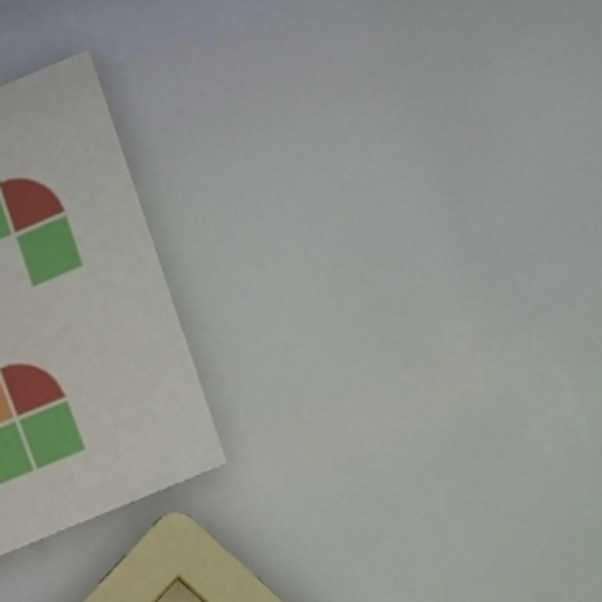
What's the depth to the spot at (523, 453)?
A) 782 mm
B) 493 mm
C) 1242 mm
Answer: A)
How far is the spot at (281, 467) from me, looking through this camera?
A) 777 mm
B) 2182 mm
C) 1096 mm
D) 1547 mm
Answer: A)
The spot at (7, 412) is how far from the camera?
A) 772 mm
B) 1186 mm
Answer: A)
In the actual world, the spot at (355, 537) is how far from the spot at (523, 453)?
A) 40 mm
B) 58 mm
C) 27 mm
Answer: A)
